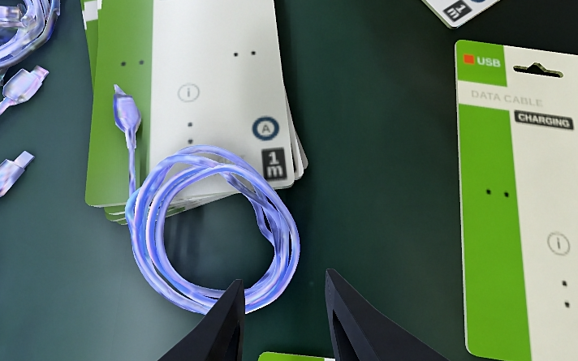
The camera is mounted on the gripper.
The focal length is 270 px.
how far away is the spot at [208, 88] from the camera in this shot about 14.6 centimetres
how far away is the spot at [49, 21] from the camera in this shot about 16.7 centimetres
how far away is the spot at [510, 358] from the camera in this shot about 12.8 centimetres
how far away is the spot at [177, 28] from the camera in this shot about 15.6 centimetres
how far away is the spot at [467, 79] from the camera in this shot about 16.7 centimetres
